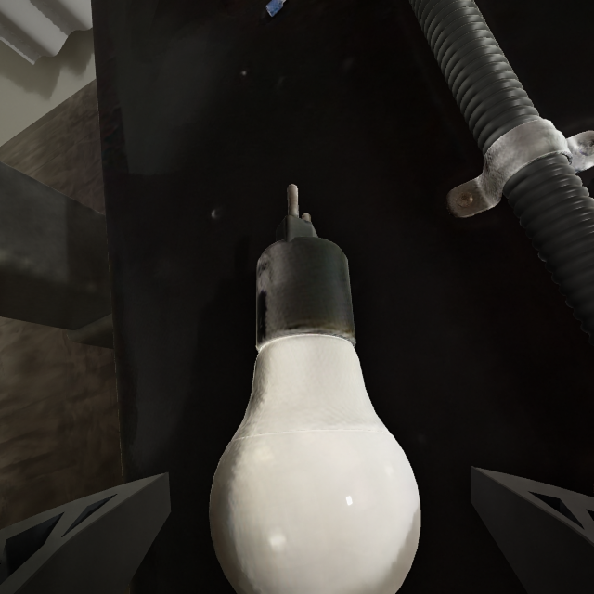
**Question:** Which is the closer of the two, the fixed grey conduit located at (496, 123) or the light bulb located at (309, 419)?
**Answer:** the light bulb

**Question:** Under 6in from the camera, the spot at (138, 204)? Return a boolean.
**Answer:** false

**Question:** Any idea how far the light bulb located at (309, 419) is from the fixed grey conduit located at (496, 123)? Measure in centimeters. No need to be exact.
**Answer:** 11cm

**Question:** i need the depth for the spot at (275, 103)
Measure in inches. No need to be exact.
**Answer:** 8in

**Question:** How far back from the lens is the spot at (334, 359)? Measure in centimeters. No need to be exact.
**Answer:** 12cm

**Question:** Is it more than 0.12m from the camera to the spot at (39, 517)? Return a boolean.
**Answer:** false

